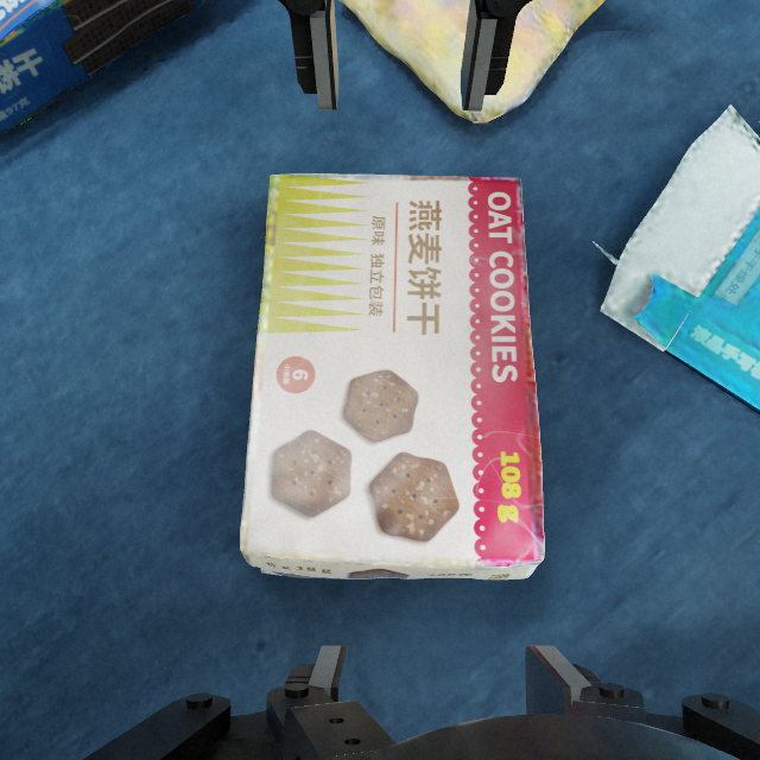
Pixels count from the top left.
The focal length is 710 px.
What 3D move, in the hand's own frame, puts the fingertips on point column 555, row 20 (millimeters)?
Right: 73 mm, up: 276 mm, forward: 144 mm
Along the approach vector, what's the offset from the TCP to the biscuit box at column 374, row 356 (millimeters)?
Approx. 64 mm
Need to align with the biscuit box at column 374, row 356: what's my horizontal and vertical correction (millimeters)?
Left: 17 mm, up: 95 mm
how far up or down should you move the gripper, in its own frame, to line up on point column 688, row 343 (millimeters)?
Up: 108 mm
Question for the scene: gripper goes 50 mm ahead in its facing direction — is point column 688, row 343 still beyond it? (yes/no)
Yes
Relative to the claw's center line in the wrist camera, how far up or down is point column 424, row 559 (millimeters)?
Up: 27 mm
